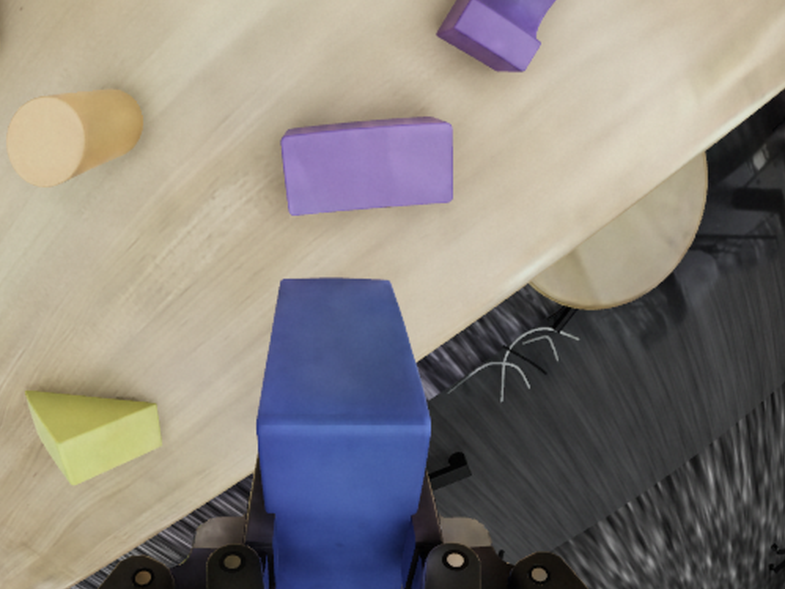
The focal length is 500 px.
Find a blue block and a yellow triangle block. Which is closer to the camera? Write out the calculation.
Blue block: pixel (334, 424), depth ~ 10.1 cm
Yellow triangle block: pixel (84, 443), depth ~ 29.1 cm
Depths: 10.1 < 29.1
Closer to the camera: blue block
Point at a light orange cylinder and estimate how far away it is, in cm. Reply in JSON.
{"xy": [98, 123], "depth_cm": 17.7}
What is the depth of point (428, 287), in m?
0.29
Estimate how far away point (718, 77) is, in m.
0.21
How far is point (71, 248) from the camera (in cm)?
26.6
